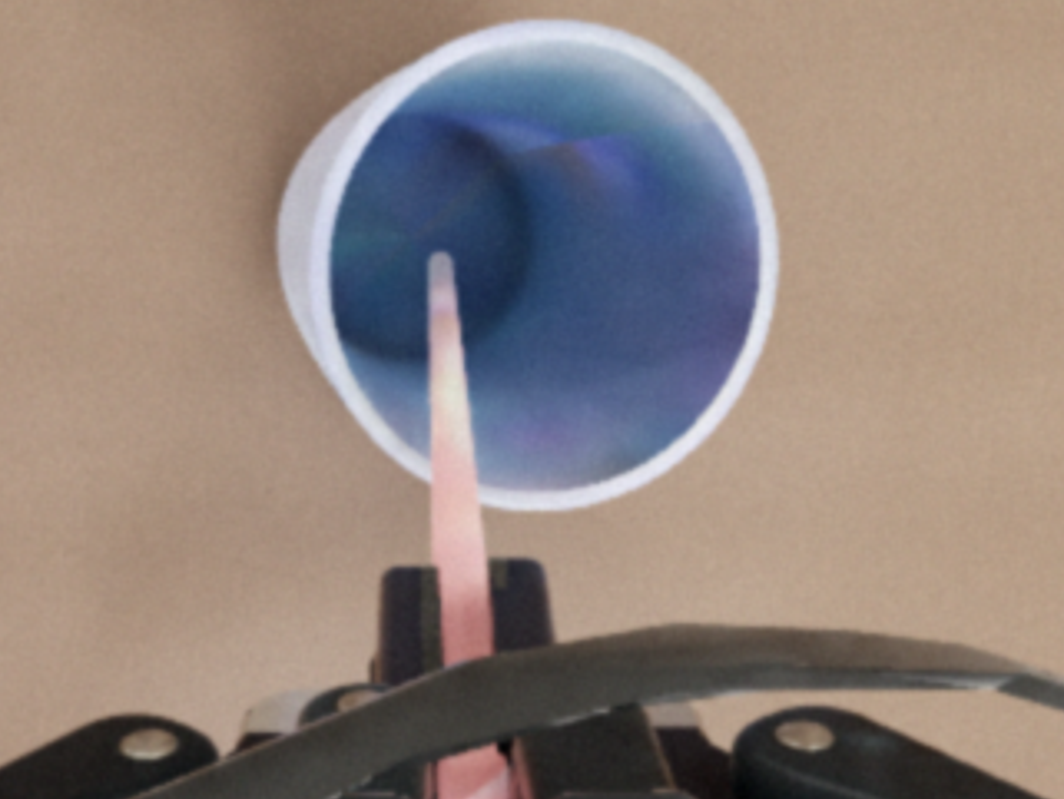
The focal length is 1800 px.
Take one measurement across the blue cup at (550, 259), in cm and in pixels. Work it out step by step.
Physical size: about 7.9 cm
Opposite edges: (335, 389), (748, 140)
Apparent size = sqrt((748 - 335)^2 + (389 - 140)^2) = 482 px
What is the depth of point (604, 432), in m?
0.320
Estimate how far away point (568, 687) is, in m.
0.057
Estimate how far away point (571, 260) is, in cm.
37.2
